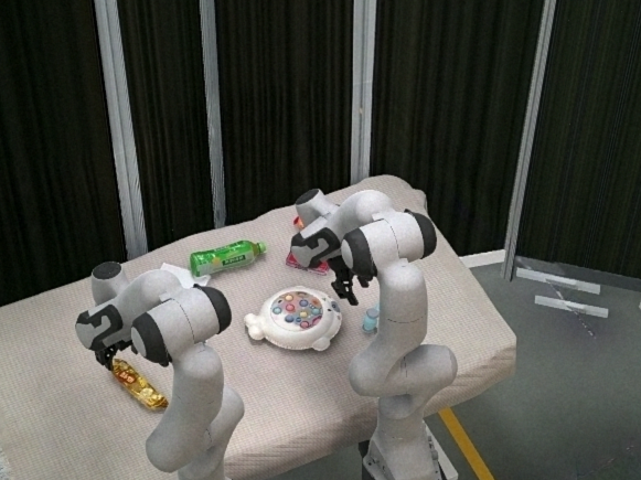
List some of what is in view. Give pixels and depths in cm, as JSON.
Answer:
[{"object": "golden snack bag", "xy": [134, 382], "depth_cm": 366.8}, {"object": "green drink bottle", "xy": [223, 260], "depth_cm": 393.4}]

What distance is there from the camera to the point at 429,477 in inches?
134.44

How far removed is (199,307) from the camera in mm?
2932

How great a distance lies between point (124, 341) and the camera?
3.392m

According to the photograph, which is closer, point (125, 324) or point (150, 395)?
point (125, 324)

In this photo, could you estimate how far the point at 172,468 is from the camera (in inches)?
122.15

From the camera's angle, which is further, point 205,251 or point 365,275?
point 205,251

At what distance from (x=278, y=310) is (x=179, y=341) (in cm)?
91.1

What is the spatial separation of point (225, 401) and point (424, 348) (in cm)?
47.9

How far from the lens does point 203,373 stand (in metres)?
2.926

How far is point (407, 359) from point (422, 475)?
340mm

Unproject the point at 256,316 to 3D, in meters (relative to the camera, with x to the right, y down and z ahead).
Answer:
(-0.174, 0.207, 3.819)

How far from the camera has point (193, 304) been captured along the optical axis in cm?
293.3

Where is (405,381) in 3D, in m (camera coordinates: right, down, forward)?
(0.196, 0.325, 3.234)

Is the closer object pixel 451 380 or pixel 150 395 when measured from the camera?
pixel 451 380

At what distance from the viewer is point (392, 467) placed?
3.407 meters

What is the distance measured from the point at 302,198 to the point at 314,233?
0.209 meters

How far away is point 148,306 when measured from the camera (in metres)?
2.989
